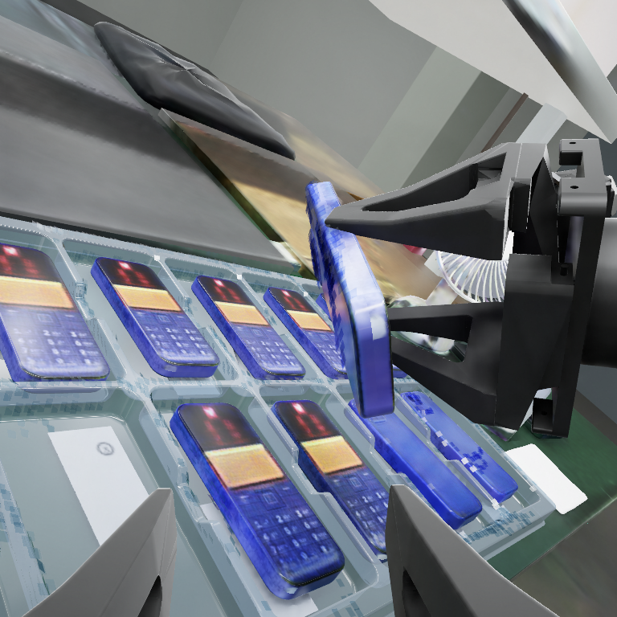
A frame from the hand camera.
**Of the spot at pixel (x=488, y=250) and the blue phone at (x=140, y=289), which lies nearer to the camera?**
The spot at pixel (x=488, y=250).

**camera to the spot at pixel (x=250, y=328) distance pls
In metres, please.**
0.48 m.

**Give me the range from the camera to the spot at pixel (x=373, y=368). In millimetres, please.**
193 mm.

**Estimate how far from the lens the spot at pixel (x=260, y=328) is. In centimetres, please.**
48 cm.

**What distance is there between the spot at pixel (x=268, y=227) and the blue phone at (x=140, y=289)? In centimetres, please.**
34 cm.

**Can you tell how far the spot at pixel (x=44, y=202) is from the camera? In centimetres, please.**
46 cm.

